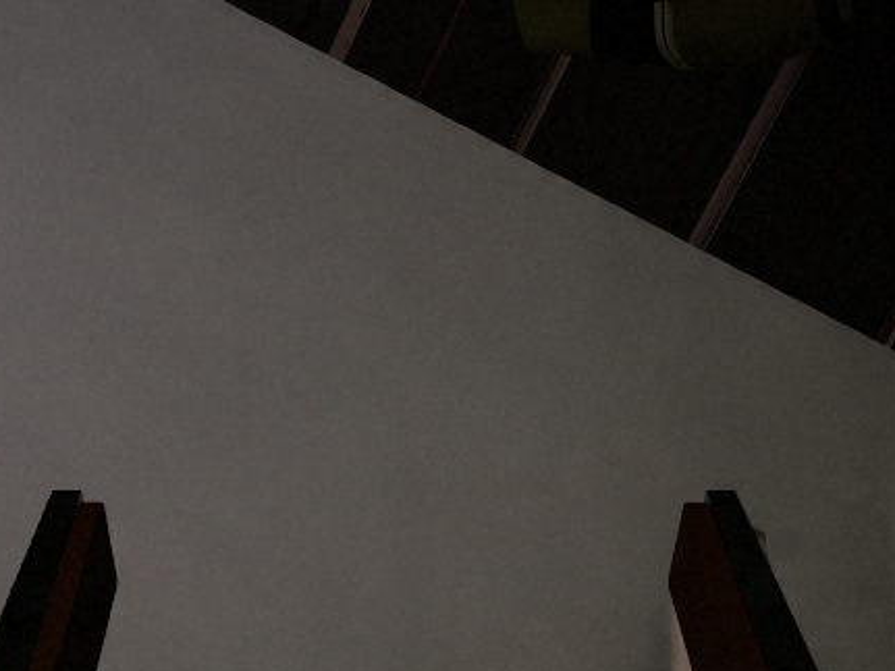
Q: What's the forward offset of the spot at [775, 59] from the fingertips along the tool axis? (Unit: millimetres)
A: 190
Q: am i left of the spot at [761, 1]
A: yes
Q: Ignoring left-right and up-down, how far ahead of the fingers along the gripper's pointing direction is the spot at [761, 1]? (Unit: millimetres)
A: 182
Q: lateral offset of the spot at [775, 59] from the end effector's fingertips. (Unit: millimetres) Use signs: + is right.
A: +104
